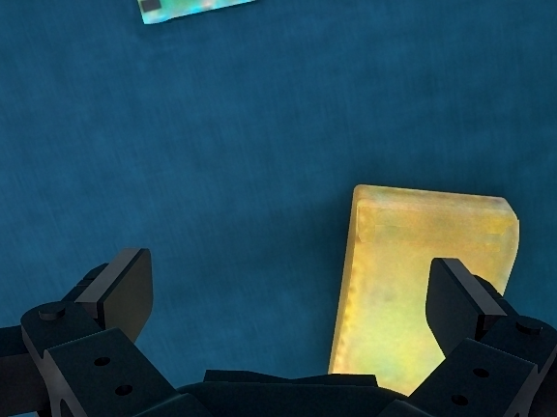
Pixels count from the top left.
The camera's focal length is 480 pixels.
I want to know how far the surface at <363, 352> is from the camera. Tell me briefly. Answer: 220 mm or so.
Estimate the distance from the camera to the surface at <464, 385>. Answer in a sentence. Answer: Its depth is about 73 mm.
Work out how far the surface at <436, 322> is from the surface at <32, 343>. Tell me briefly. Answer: About 103 mm apart.
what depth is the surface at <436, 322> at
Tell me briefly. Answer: Around 137 mm.
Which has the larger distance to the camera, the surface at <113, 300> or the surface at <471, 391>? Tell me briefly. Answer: Probably the surface at <113, 300>.
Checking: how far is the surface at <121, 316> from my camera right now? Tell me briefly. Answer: Depth: 121 mm.
